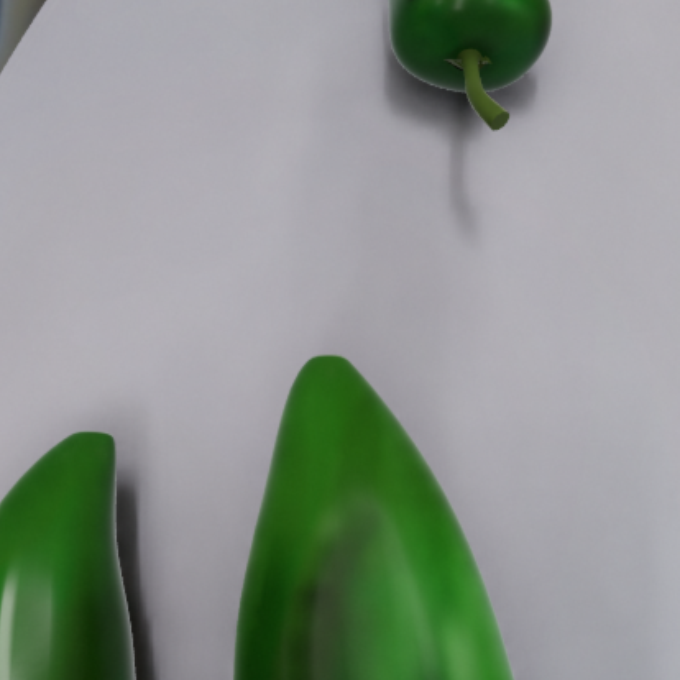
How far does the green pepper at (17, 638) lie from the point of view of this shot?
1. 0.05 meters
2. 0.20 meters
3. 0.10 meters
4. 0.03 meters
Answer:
3. 0.10 meters
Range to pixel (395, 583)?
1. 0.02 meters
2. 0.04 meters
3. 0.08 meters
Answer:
3. 0.08 meters
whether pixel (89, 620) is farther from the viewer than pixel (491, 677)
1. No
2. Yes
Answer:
2. Yes
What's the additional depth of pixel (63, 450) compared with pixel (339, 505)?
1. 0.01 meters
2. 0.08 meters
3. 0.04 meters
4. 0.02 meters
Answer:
3. 0.04 meters
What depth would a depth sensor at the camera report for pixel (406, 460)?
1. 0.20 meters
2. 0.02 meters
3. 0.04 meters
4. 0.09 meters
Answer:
4. 0.09 meters
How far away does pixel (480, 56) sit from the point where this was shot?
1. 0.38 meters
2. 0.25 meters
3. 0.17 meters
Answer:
3. 0.17 meters
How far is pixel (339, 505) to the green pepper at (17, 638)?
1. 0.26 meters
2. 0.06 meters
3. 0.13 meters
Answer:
2. 0.06 meters
